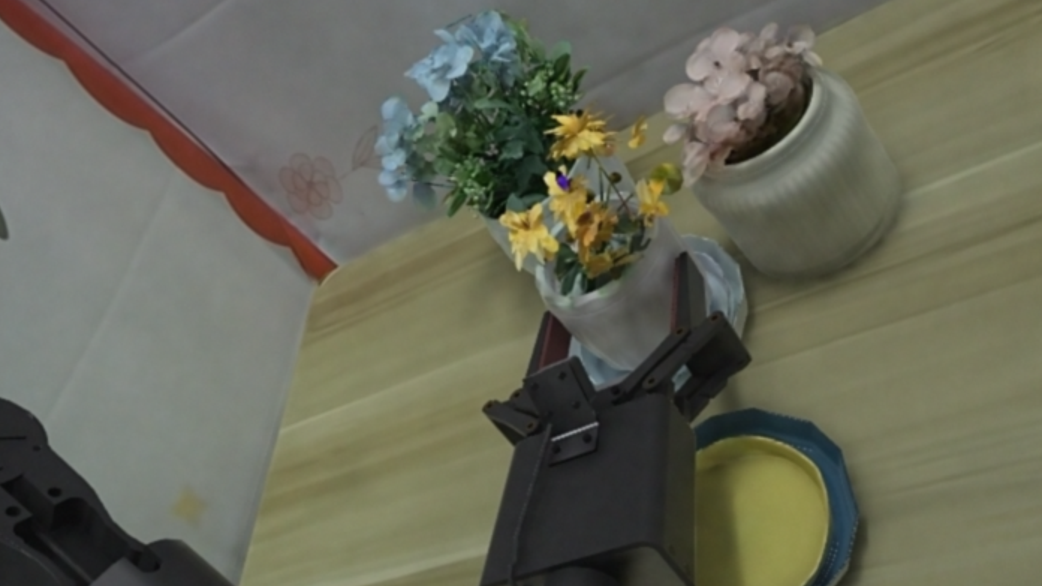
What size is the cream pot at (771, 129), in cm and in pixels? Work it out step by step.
Real size ≈ 15.4 cm
Opposite edges: (703, 40), (850, 262)
Apparent size = √((850 - 703)² + (262 - 40)²) = 266 px
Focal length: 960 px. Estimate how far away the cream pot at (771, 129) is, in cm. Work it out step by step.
Depth = focal length · real size / apparent size = 960 · 15.4 / 266 = 55.6 cm
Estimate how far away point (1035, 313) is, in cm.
48.6
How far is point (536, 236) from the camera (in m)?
0.523
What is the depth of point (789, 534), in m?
0.498
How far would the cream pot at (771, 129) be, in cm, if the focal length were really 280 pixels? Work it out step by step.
Depth = focal length · real size / apparent size = 280 · 15.4 / 266 = 16.2 cm
